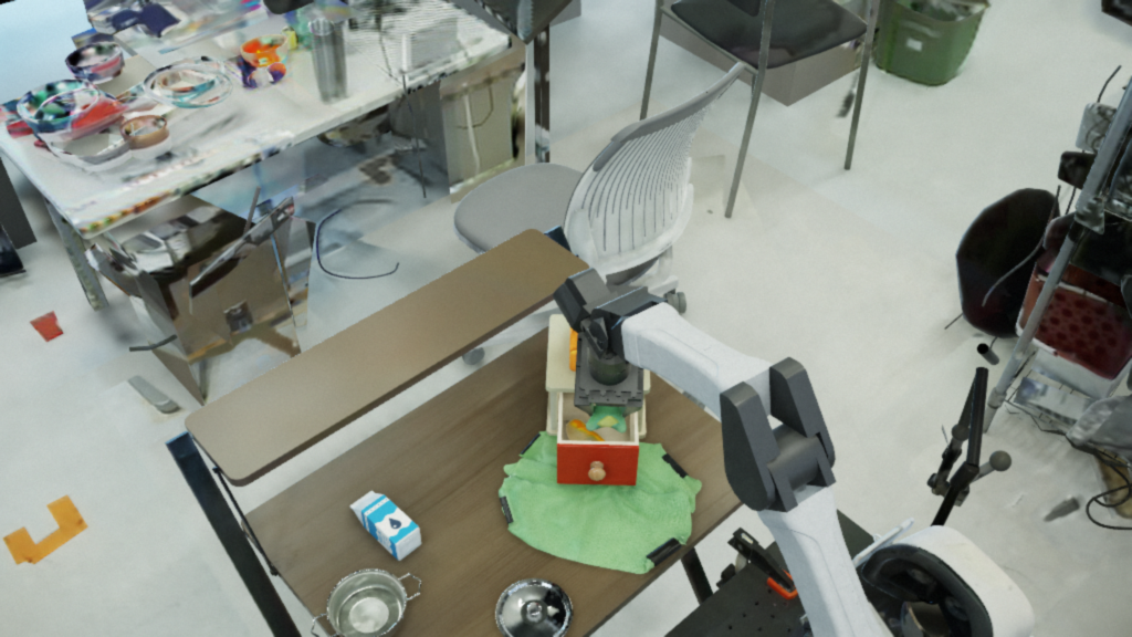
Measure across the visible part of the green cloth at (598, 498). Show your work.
Physical size: about 26.6 cm
Edges: (504, 480), (690, 517)
Size in pixels = sqrt((690 - 504)^2 + (517 - 480)^2) = 190 px
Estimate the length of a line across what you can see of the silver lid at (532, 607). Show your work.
Physical size: about 9.7 cm
Edges: (496, 607), (572, 607)
Size in pixels = 572 - 496 = 76 px
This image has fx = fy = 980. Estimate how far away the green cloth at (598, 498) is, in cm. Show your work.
Distance = focal length * physical size / size in pixels = 980 * 26.6 / 190 = 137.2 cm
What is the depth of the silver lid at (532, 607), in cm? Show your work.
Distance = focal length * physical size / size in pixels = 980 * 9.7 / 76 = 125.1 cm
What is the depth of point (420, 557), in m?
1.31
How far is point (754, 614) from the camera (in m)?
1.24
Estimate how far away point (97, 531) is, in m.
2.16
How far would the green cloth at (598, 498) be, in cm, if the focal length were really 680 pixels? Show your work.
Distance = focal length * physical size / size in pixels = 680 * 26.6 / 190 = 95.2 cm
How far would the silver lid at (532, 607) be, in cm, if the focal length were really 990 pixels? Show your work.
Distance = focal length * physical size / size in pixels = 990 * 9.7 / 76 = 126.4 cm
